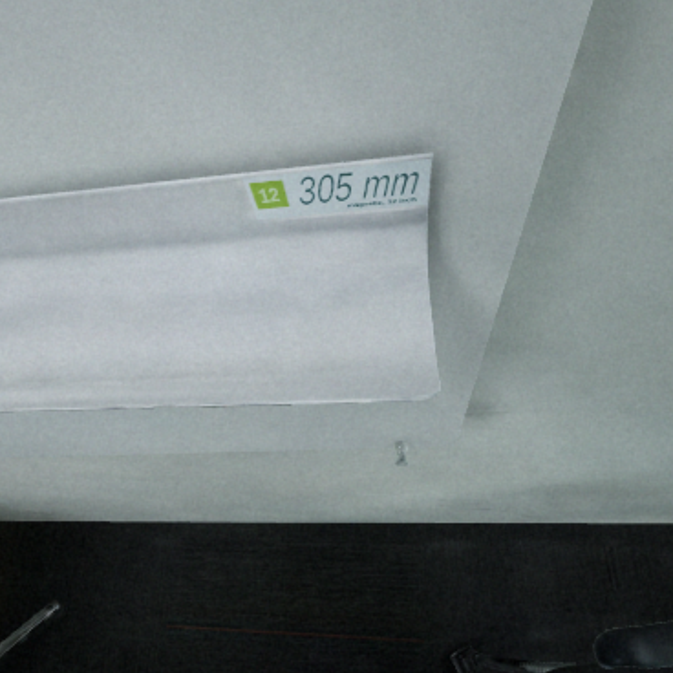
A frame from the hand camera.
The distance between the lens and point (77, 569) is one hundred thirteen centimetres.
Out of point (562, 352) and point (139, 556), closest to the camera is point (562, 352).
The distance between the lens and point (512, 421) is forty-one centimetres.
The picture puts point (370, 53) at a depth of eleven centimetres.
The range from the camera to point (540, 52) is eleven centimetres.
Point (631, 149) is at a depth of seventeen centimetres.
